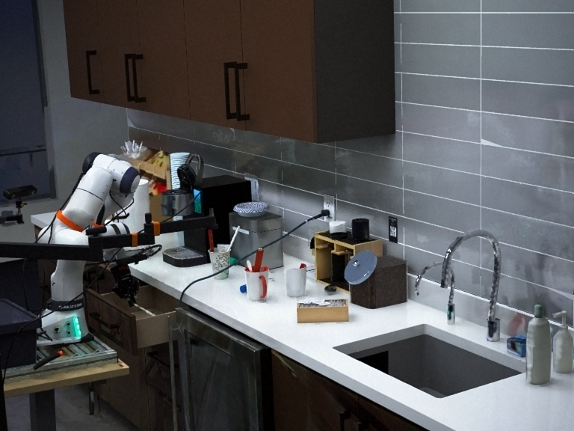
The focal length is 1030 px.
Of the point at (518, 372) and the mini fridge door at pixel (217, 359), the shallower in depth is the point at (518, 372).
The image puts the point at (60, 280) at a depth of 3.60 m.
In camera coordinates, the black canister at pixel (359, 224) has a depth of 3.81 m.
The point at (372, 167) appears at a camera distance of 3.85 m.
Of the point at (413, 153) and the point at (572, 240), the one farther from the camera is the point at (413, 153).
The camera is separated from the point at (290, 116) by 3.63 m.
